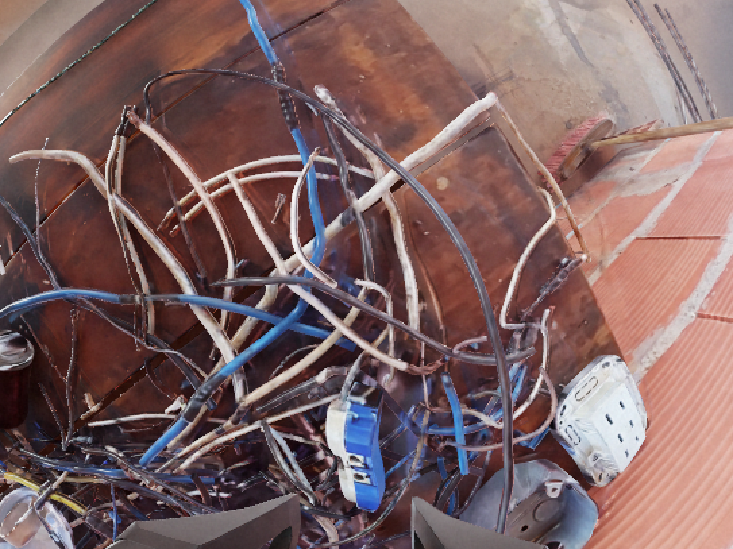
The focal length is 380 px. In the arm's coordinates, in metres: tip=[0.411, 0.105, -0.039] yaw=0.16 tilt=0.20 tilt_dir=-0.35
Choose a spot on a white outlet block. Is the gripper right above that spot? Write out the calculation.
White outlet block: pixel (613, 420)
Spot straight below the gripper: (344, 453)
Error right in the image: about 0.166 m
Error up in the image: about -0.013 m (measured in the arm's xy plane; from this camera angle, the point appears above the landing spot)
Image right, in the arm's axes = (cos(yaw), sin(yaw)) = (cos(0.16), sin(0.16)) = (0.987, 0.159)
Image up, in the arm's axes = (-sin(yaw), cos(yaw)) = (-0.159, 0.987)
Move = error right * image right + error up * image up = 0.166 * (0.987, 0.159) + (-0.013) * (-0.159, 0.987) = (0.166, 0.014) m
Goal = tip + move = (0.411, 0.105) + (0.166, 0.014) = (0.577, 0.119) m
Distance to move = sqrt(0.166^2 + 0.014^2) = 0.167 m
Lined up (within 0.02 m)? 0.167 >= 0.02, so no
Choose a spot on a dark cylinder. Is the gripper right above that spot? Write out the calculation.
Dark cylinder: pixel (3, 383)
Spot straight below the gripper: (344, 453)
Error right in the image: about -0.200 m
Error up in the image: about 0.019 m
Image right, in the arm's axes = (cos(yaw), sin(yaw)) = (cos(0.16), sin(0.16)) = (0.987, 0.159)
Image up, in the arm's axes = (-sin(yaw), cos(yaw)) = (-0.159, 0.987)
Move = error right * image right + error up * image up = -0.200 * (0.987, 0.159) + 0.019 * (-0.159, 0.987) = (-0.200, -0.013) m
Goal = tip + move = (0.411, 0.105) + (-0.200, -0.013) = (0.211, 0.092) m
Distance to move = sqrt((-0.200)^2 + (-0.013)^2) = 0.200 m
Lined up (within 0.02 m)? 0.200 >= 0.02, so no
